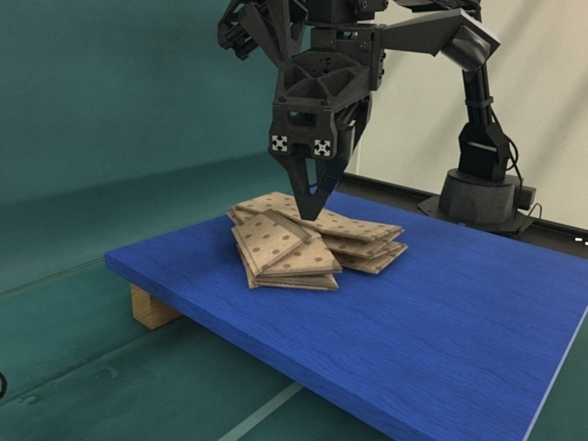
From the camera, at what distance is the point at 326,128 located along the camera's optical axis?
30.6cm

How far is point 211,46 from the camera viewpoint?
82.1cm

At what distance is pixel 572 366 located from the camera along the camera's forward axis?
1.807 feet

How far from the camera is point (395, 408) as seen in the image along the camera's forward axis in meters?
0.344

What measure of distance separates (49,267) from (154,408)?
351 millimetres

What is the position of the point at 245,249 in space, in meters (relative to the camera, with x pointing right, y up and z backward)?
(-0.054, -0.032, -0.530)

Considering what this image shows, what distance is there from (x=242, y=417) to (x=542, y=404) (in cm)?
26.3

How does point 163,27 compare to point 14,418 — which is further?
point 163,27

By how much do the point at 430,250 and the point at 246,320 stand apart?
0.291 metres

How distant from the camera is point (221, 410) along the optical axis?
457 millimetres

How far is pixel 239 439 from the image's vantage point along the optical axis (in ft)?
1.397

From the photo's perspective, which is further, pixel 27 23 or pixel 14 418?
pixel 27 23

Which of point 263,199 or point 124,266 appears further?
point 263,199

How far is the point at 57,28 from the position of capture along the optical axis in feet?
2.033

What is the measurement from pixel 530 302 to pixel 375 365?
221 mm

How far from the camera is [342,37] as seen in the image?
34.6 centimetres

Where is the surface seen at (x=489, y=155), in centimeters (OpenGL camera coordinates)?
(35.9, 12.0, -85.9)
